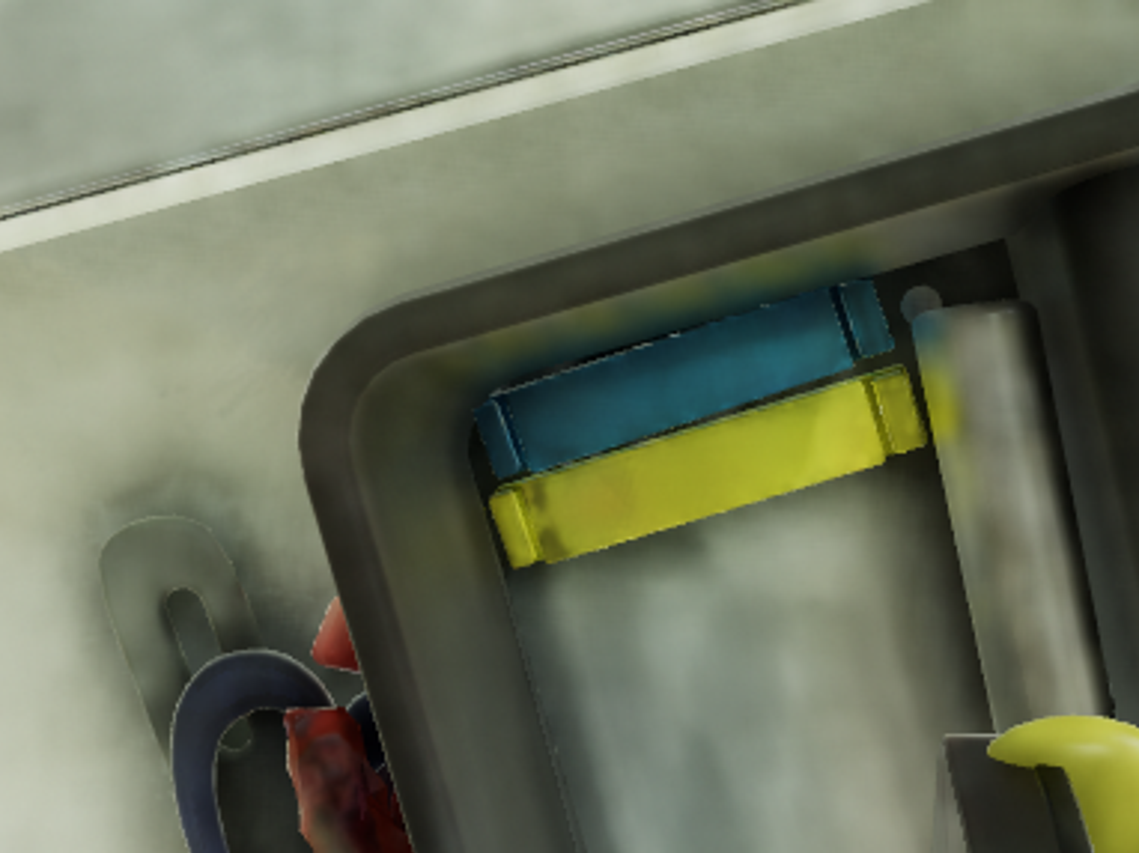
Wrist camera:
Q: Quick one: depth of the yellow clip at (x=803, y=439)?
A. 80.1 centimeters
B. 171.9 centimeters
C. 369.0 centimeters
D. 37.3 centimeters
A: D.
